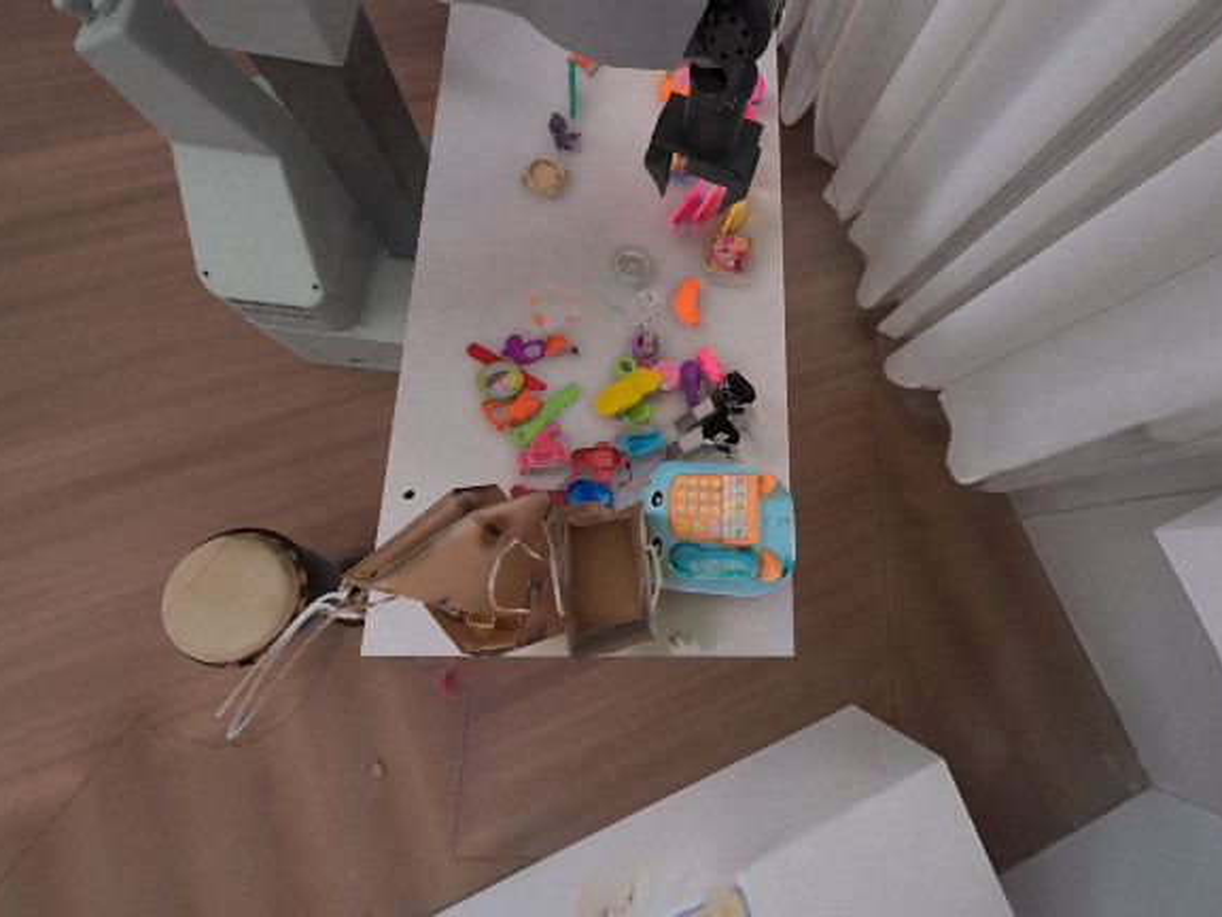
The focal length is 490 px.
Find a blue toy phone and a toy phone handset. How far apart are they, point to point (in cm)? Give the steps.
Blue toy phone: pixel (732, 516), depth ~ 51.9 cm
Toy phone handset: pixel (730, 565), depth ~ 49.6 cm
Gap in the image plane ~ 4.7 cm
Depth gap = 51.9 - 49.6 = 2.3 cm
Total distance = sqrt(gap in the image plane**2 + depth gap**2) = sqrt(4.7**2 + 2.3**2) = 5.2 cm
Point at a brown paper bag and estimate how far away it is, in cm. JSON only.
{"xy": [435, 540], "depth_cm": 35.4}
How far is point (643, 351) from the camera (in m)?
0.62
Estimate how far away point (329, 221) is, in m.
0.90
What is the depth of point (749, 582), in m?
0.52
